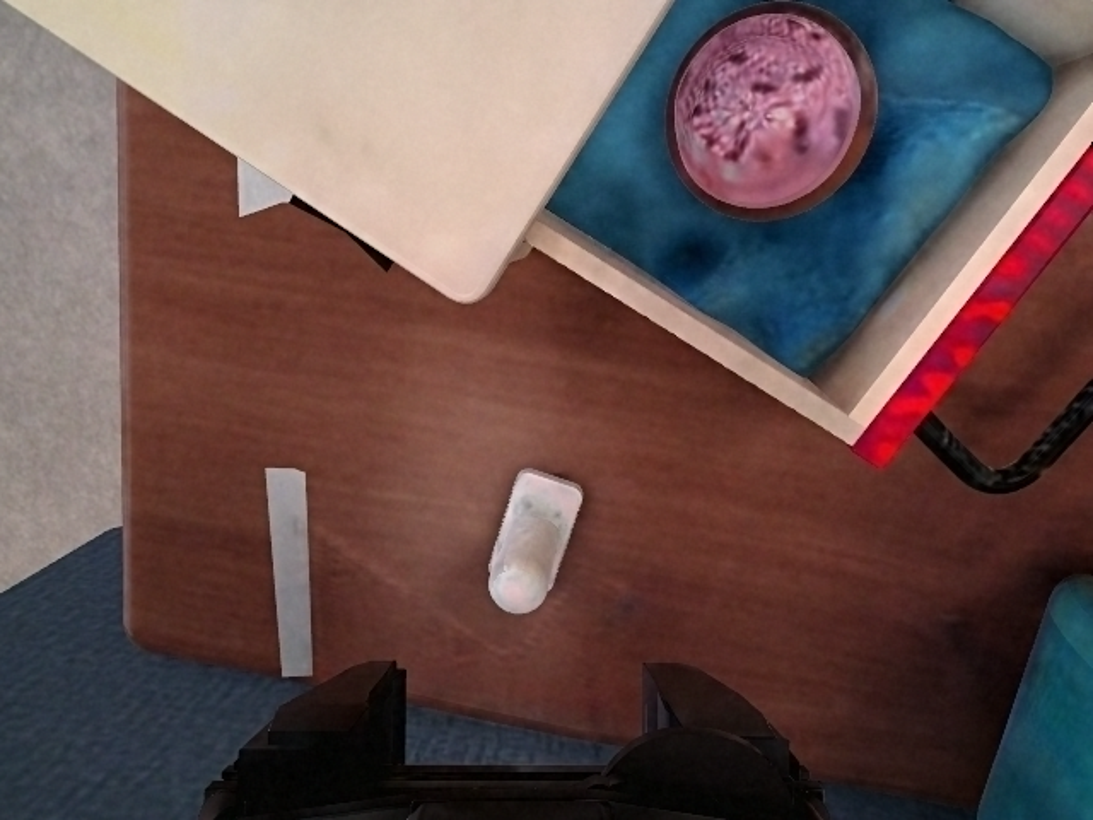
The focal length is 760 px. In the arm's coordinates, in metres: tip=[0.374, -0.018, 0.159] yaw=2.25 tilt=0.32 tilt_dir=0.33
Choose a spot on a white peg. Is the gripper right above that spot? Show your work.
White peg: at (518, 538)
Where the gripper would land: (570, 511)
Error right in the image ≈ -0.015 m
Error up in the image ≈ -0.002 m
Image right, in the arm's axes = (cos(yaw), sin(yaw)) = (cos(2.25), sin(2.25)) = (-0.628, 0.778)
Image up, in the arm's axes = (-sin(yaw), cos(yaw)) = (-0.778, -0.628)
Move = error right * image right + error up * image up = -0.015 * (-0.628, 0.778) + (-0.002) * (-0.778, -0.628) = (0.011, -0.010) m
New position = tip + move = (0.374, -0.018) + (0.011, -0.010) = (0.385, -0.028) m
Distance to move = sqrt(0.011^2 + (-0.010)^2) = 0.015 m
Lined up (within 0.02 m)? 0.015 < 0.02, so yes
